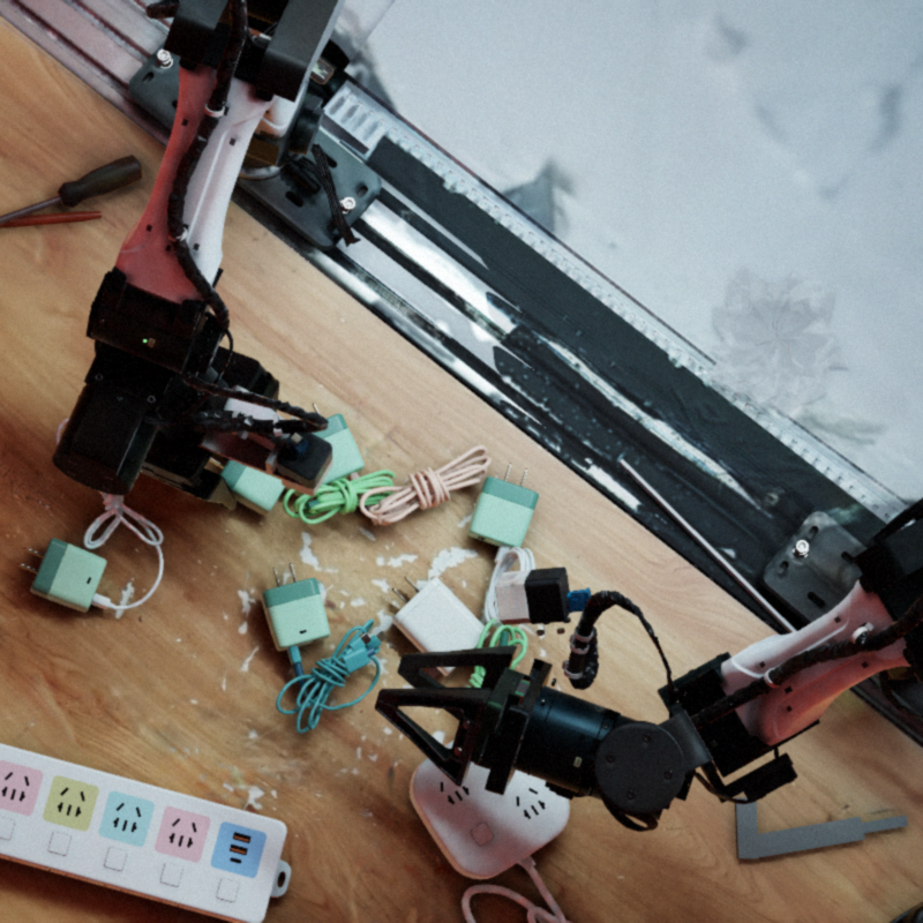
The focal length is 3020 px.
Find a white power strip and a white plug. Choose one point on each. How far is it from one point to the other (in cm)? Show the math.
White power strip: at (179, 853), depth ≈ 217.4 cm
White plug: at (448, 617), depth ≈ 222.1 cm
Offset in the image plane ≈ 25.9 cm
Depth offset = 222.1 - 217.4 = 4.7 cm
Distance = √(offset in the image plane² + depth offset²) = √(25.9² + 4.7²) = 26.3 cm
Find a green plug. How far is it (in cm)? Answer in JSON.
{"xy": [291, 620], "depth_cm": 221.6}
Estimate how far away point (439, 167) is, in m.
2.33
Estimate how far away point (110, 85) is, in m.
2.33
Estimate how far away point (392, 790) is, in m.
2.22
